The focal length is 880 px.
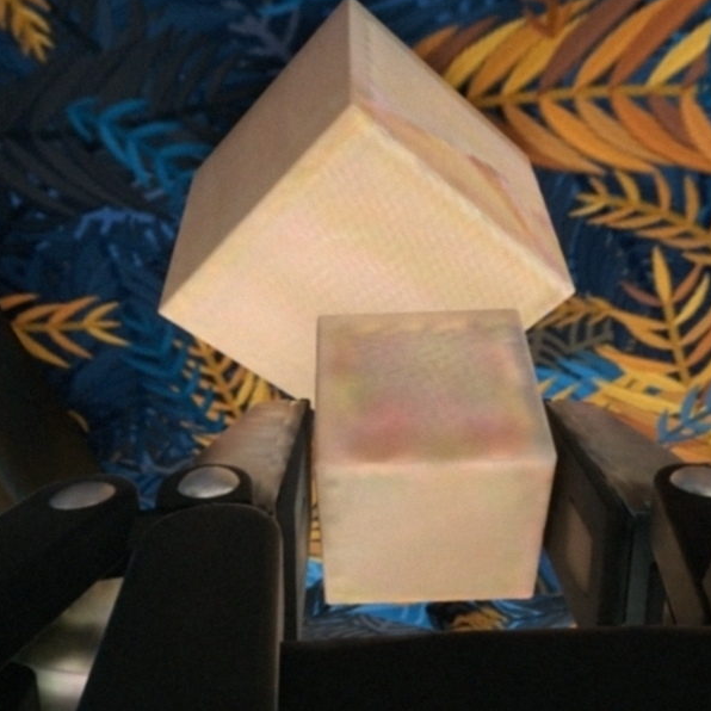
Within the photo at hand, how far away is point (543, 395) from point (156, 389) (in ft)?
0.390

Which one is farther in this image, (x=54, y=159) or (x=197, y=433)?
(x=197, y=433)

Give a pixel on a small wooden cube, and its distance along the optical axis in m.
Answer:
(410, 425), 0.111 m

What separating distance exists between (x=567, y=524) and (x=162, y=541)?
66 mm

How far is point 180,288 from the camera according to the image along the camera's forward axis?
0.570ft

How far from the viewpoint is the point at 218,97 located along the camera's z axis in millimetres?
210

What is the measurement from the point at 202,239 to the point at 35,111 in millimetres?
66

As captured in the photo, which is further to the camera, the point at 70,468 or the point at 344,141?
the point at 70,468

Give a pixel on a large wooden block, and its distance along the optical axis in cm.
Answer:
(416,177), 15.9 cm

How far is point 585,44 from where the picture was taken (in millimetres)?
203

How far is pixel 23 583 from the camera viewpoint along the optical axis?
6.9 cm

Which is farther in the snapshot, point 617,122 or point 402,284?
point 617,122

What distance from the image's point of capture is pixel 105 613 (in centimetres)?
7.9

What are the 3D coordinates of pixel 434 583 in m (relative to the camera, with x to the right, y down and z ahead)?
(0.011, 0.032, 0.123)

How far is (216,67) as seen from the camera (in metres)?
0.205

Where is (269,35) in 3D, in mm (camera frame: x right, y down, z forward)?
(-20, -73, 201)

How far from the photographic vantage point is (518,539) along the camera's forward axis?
11.7 centimetres

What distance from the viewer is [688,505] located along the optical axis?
83 mm

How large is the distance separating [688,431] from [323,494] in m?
0.206
